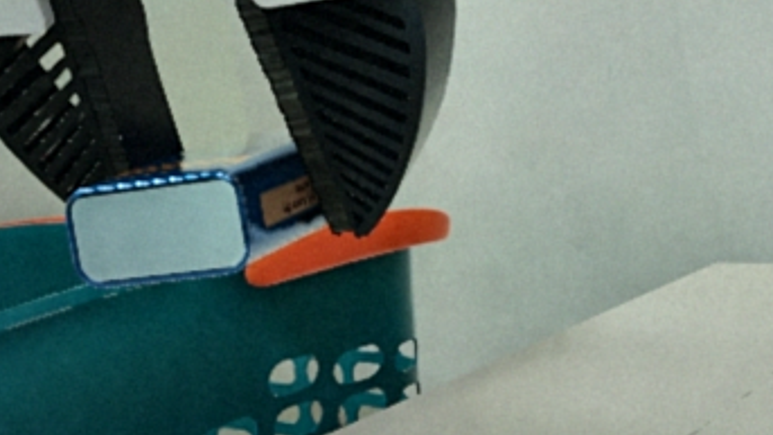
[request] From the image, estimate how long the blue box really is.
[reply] 5.0cm
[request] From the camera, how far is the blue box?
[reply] 32.6cm
